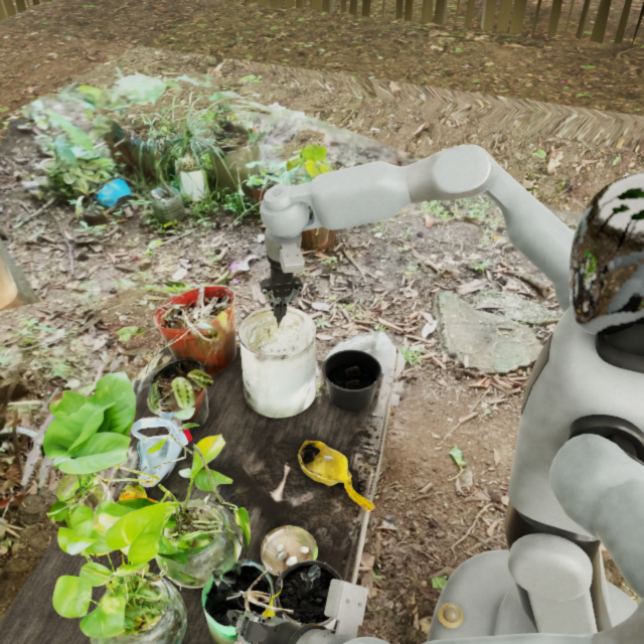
[INFO] the large red pot located at (208, 332) distance to camera: 1.61 meters.
[INFO] farther target (the yellow scoop located at (319, 469), the broken slab located at (508, 337)): The broken slab.
[INFO] the white bucket located at (266, 386) camera distance: 1.51 meters.
